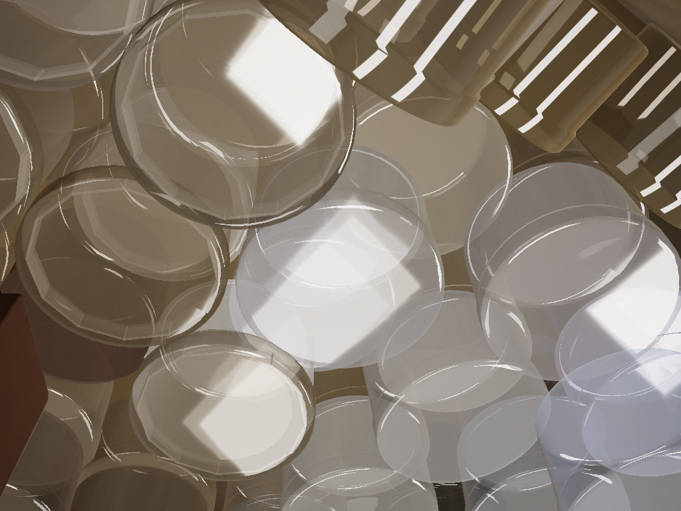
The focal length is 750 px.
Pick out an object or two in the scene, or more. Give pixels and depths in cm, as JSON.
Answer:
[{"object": "clear container", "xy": [358, 237], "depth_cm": 32.2}]

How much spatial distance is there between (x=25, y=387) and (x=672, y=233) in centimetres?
47.2

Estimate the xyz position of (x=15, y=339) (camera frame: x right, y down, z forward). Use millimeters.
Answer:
(-34, 9, 78)

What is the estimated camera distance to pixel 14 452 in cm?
7.8

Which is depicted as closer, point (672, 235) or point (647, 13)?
point (647, 13)

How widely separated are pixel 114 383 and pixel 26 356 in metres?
0.48

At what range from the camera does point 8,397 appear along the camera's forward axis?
0.08m

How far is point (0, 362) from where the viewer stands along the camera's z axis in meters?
0.07

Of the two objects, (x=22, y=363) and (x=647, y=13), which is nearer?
(x=22, y=363)

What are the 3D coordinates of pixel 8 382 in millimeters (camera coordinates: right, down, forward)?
(-34, 13, 76)

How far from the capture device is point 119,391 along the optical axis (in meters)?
0.54

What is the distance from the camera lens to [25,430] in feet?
0.26

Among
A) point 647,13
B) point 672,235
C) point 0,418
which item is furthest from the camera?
point 672,235

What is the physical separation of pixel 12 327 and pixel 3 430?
0.034 ft

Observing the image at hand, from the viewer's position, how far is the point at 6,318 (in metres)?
0.08

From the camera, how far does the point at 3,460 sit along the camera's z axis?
2.96 inches

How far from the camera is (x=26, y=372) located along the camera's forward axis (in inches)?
3.18
